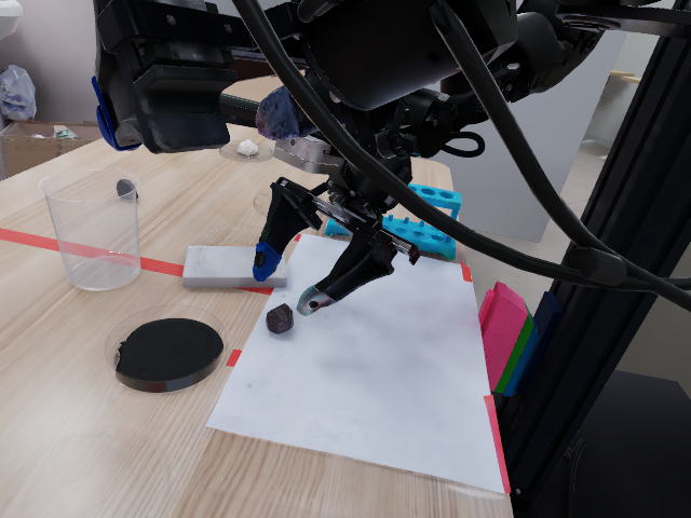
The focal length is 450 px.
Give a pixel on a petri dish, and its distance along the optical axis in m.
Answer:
(165, 348), 0.361 m

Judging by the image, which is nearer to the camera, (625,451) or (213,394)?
(213,394)

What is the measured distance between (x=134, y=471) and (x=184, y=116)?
23.2 cm

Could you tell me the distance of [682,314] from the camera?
1032 millimetres

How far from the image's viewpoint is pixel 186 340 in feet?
1.220

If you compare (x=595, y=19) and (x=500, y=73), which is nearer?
(x=595, y=19)

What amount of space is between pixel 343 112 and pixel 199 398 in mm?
242

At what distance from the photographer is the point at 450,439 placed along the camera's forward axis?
324mm

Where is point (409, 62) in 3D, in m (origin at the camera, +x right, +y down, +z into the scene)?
(0.021, -0.063, 0.143)

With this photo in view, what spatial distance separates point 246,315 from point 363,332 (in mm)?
109

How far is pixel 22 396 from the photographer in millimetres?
306

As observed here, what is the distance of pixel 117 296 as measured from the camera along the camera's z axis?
0.410 metres

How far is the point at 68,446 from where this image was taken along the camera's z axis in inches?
11.05

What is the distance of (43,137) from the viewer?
6.109ft

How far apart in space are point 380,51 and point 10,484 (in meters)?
0.304

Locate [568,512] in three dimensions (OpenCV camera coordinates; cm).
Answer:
(26.0, 29.5, 52.1)

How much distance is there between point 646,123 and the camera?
328 mm

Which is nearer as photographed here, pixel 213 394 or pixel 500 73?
pixel 213 394

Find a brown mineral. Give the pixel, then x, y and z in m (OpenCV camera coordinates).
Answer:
(284,318), at (-0.053, 0.052, 0.390)

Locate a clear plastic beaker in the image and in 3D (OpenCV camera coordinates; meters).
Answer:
(107, 248), at (-0.209, -0.009, 0.393)
